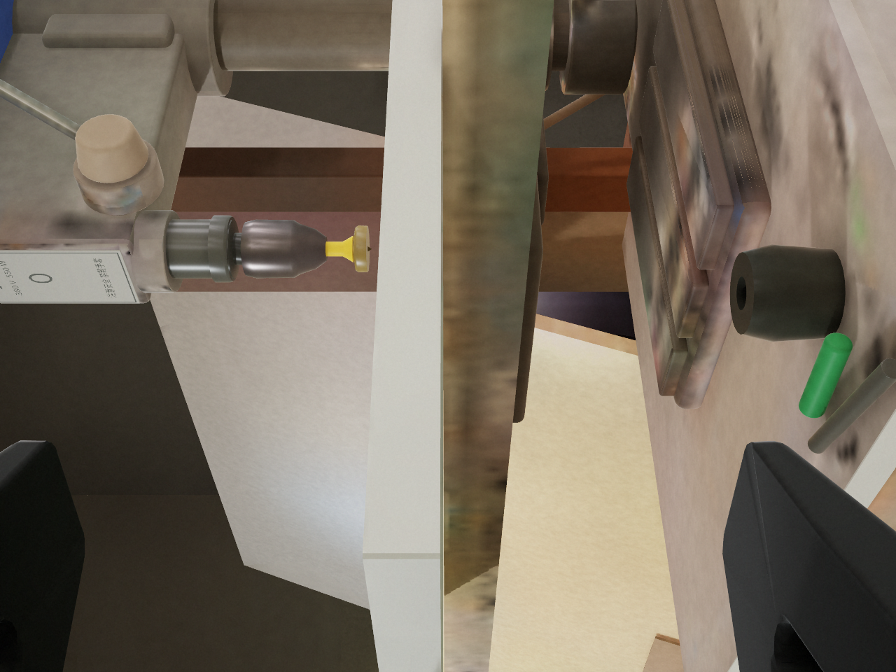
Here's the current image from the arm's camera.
hand lined up w/ pixel column 402, row 361 to within 4 cm? (yes/no)
No.

What depth would a depth sensor at the camera report for pixel column 402, row 361?
26.9 cm.

Say how far the tool tip is from pixel column 410, row 474.
15.8 cm.

In gripper-forward terms, how far away is pixel column 427, row 313 from the tips?
16.1 cm.

